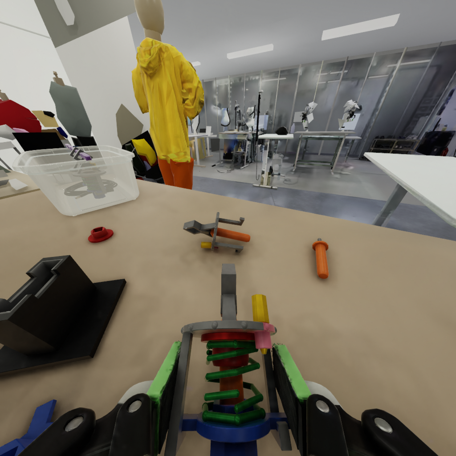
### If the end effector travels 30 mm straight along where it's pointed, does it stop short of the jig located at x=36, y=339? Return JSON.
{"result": false}

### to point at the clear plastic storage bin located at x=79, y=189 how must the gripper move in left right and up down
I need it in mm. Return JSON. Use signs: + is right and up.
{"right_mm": -333, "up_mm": 200}

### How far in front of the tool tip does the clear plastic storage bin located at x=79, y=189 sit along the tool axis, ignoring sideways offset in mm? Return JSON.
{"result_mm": 210}

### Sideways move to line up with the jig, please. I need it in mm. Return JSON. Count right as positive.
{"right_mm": -159}

